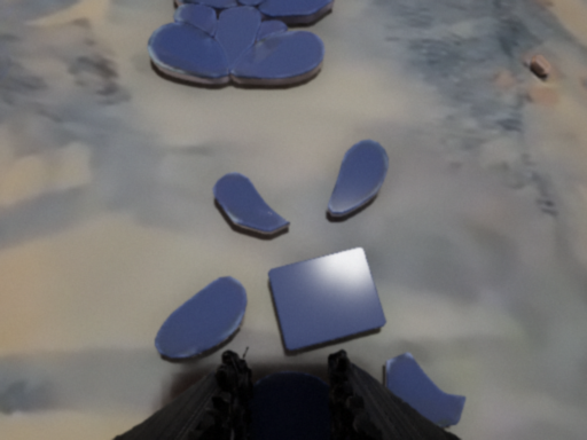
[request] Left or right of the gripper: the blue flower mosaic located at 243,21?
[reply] My answer: left.
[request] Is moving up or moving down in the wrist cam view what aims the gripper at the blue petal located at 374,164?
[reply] It's up.
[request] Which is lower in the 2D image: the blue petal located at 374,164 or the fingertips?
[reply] The fingertips are lower in the 2D image.
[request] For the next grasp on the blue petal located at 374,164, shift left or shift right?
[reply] Going by the photo, right.
